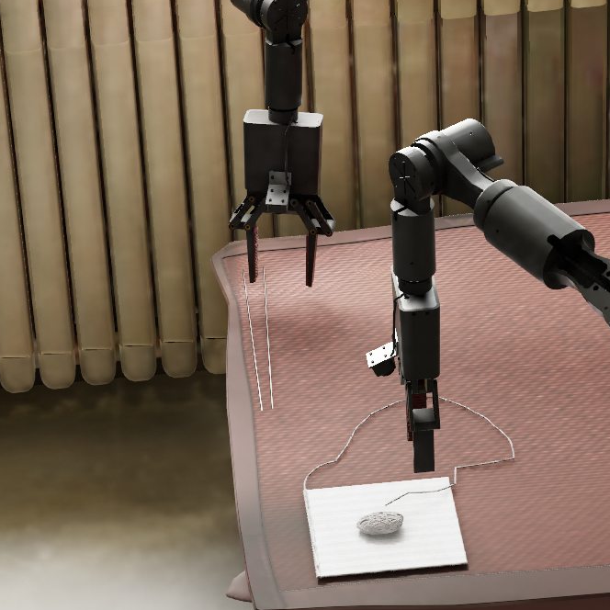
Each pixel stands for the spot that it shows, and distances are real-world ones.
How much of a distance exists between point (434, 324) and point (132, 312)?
3.533 ft

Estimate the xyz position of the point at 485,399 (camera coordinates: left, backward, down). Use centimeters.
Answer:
(-22.0, -391.7, 11.5)

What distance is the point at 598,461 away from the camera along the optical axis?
3801 mm

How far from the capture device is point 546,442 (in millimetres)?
3838

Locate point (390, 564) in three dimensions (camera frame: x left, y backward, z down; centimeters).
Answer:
(-9.8, -364.6, 29.5)

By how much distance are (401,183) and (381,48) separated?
0.89 m

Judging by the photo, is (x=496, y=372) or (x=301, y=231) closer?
(x=496, y=372)

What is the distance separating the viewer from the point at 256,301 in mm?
4118

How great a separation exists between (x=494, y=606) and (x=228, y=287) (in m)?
0.69

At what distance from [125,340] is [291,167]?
0.58 metres

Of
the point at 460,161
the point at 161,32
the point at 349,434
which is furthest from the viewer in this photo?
the point at 161,32

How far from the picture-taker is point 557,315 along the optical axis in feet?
13.32

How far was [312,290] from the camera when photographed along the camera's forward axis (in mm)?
4133

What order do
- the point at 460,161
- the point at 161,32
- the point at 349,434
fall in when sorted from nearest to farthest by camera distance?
the point at 460,161 → the point at 349,434 → the point at 161,32

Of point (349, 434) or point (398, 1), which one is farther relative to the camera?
point (398, 1)

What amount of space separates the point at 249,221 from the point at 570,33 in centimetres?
55.0

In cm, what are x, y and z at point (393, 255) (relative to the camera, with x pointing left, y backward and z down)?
(-9.5, -346.4, -5.3)

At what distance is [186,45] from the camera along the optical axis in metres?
4.25

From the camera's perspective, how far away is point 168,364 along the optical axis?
452.3cm

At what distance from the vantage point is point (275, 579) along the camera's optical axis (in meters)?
3.64

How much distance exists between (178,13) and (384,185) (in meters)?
0.39

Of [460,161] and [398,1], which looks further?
[398,1]

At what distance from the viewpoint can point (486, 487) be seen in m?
3.77
